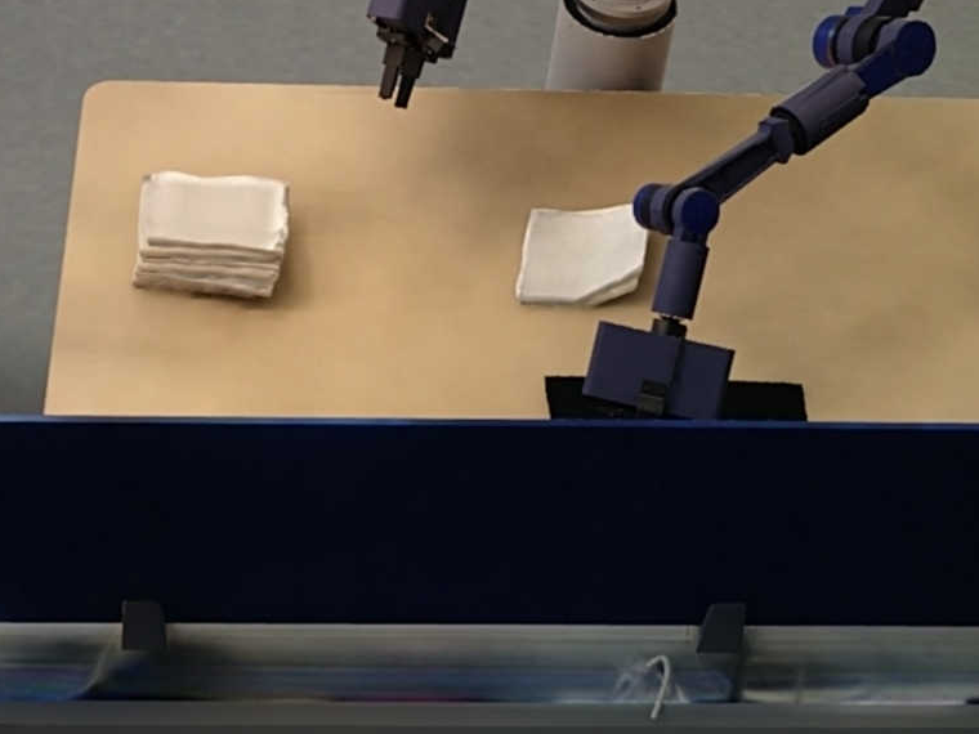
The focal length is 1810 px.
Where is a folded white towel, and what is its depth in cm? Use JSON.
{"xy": [608, 263], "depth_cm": 221.5}
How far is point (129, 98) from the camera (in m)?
2.430
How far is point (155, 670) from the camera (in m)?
1.797
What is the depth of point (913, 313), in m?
2.223
